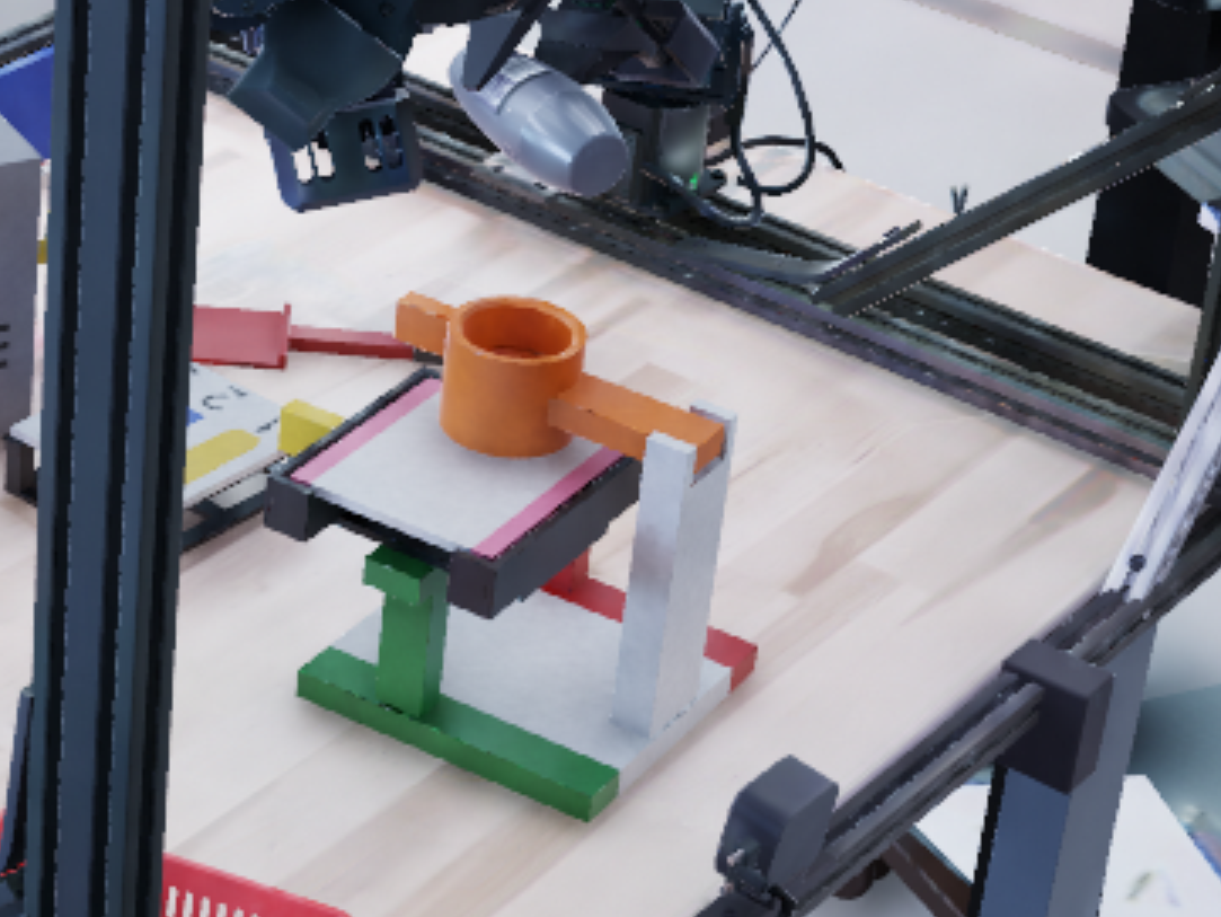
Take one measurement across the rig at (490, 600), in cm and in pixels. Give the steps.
Real size ≈ 17.7 cm
Endpoints: (425, 750), (588, 376)
Apparent size = √((588 - 425)² + (750 - 376)²) = 408 px
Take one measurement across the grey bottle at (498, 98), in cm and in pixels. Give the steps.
Real size ≈ 4.0 cm
Endpoints: (477, 126), (530, 57)
Apparent size = √((530 - 477)² + (126 - 57)²) = 87 px
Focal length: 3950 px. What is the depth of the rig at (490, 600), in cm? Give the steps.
Distance = focal length × real size / apparent size = 3950 × 17.7 / 408 = 171.4 cm
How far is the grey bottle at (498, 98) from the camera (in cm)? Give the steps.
Distance = focal length × real size / apparent size = 3950 × 4.0 / 87 = 181.6 cm
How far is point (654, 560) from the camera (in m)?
1.668
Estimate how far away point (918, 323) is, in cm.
209.2
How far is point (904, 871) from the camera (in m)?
2.943
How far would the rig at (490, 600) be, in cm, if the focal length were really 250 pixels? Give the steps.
Distance = focal length × real size / apparent size = 250 × 17.7 / 408 = 10.8 cm
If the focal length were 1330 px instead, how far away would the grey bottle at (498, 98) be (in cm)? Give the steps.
Distance = focal length × real size / apparent size = 1330 × 4.0 / 87 = 61.1 cm
